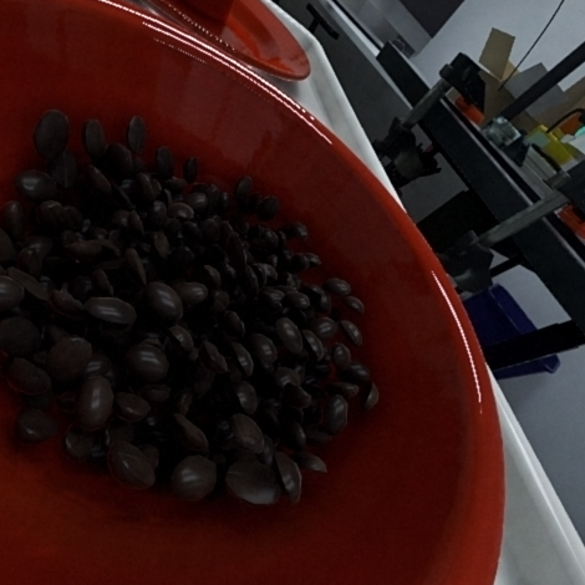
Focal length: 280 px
Which is more close to camera, point (x=266, y=240) or point (x=87, y=412)?
Going with point (x=87, y=412).
Tell me which of point (x=242, y=464) and point (x=347, y=426) sits nearer to the lens.
Point (x=242, y=464) is closest.
Point (x=60, y=398) to point (x=561, y=204), how far? Use millimetres.
Looks like 361 millimetres.
From where this photo was taken, how far away is point (x=60, y=398)? Use millimetres.
52 millimetres or so.
How much distance separates the camera from point (x=561, y=204)? Use millimetres.
280 millimetres from the camera.
